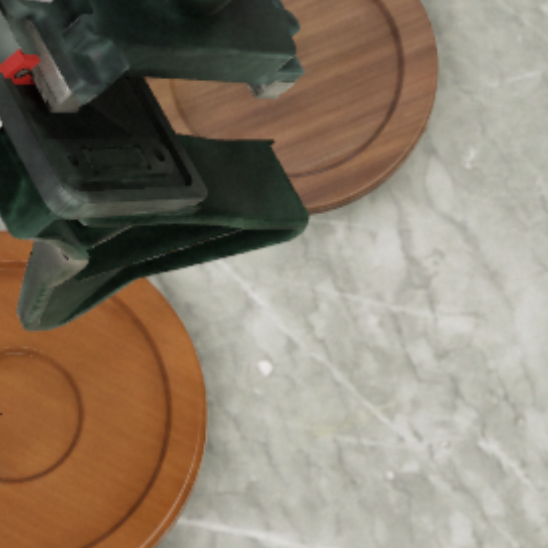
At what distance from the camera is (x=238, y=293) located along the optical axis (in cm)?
88.1

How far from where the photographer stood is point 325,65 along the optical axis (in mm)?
895

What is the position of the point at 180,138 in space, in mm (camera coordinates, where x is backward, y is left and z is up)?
(-651, 20, 29)

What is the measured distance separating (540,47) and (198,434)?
0.522ft

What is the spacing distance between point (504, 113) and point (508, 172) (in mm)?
18

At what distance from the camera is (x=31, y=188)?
23.50 inches

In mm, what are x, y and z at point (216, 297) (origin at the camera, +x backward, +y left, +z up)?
(-881, 17, -7)

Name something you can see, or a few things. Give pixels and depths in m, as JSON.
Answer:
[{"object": "reddish brown coaster", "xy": [13, 518], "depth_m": 0.853}]

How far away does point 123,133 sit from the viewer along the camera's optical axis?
625mm

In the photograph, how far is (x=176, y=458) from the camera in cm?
85.5

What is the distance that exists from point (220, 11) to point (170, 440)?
0.24 meters

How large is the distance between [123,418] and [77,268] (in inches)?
8.46

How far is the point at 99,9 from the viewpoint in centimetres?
60.7

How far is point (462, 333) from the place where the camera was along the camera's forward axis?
878mm

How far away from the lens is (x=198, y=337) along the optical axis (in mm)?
878
